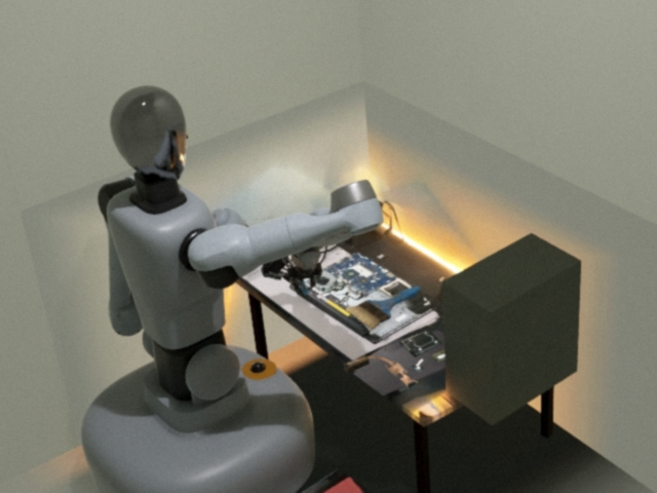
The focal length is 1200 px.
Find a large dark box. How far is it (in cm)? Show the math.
Location: (493, 331)
Opposite edges: (511, 243), (511, 412)
Size in the image = 412 − 243 = 169 px
Real size ≈ 40.9 cm
Depth = focal length × real size ÷ size in the image = 1200 × 40.9 ÷ 169 = 290.4 cm
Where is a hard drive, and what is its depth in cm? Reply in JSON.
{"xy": [416, 342], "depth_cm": 316.7}
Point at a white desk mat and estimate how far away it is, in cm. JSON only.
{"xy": [340, 332], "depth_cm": 325.1}
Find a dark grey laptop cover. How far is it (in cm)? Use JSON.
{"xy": [397, 350], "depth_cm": 315.3}
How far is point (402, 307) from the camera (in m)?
3.32
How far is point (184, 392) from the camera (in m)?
3.03
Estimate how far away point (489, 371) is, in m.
2.80
